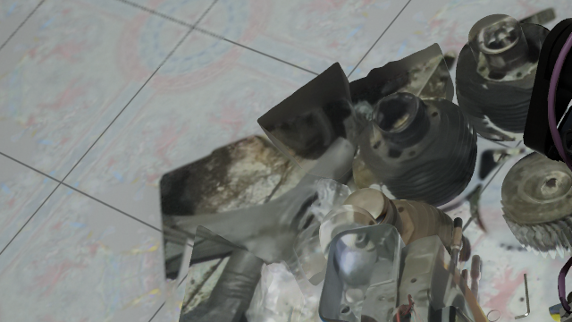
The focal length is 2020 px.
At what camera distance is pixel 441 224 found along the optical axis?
237.3 cm

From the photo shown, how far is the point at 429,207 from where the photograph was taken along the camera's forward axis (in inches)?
93.64

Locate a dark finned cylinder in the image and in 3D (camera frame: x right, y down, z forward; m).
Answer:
(435, 148), at (0.180, -0.016, 2.423)

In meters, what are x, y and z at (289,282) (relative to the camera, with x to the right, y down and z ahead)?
(0.004, 0.147, 2.448)

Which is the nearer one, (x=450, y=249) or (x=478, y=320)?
(x=478, y=320)

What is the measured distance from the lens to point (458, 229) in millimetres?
2296

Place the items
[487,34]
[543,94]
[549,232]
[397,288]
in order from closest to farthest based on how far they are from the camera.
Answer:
[543,94], [397,288], [549,232], [487,34]

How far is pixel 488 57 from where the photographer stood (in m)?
2.412

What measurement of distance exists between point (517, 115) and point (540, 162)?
103 mm

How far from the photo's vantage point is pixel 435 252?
2040 mm

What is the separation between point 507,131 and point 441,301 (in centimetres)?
47.3

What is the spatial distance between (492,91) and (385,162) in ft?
0.507

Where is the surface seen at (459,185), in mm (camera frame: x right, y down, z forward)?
(209, 30, 2432)

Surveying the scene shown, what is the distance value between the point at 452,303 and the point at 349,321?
114 millimetres

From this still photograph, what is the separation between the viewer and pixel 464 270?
227.8 cm

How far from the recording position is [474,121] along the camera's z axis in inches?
97.02

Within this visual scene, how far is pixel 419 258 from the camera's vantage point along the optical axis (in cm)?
203.8

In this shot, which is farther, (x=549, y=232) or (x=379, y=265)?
(x=549, y=232)
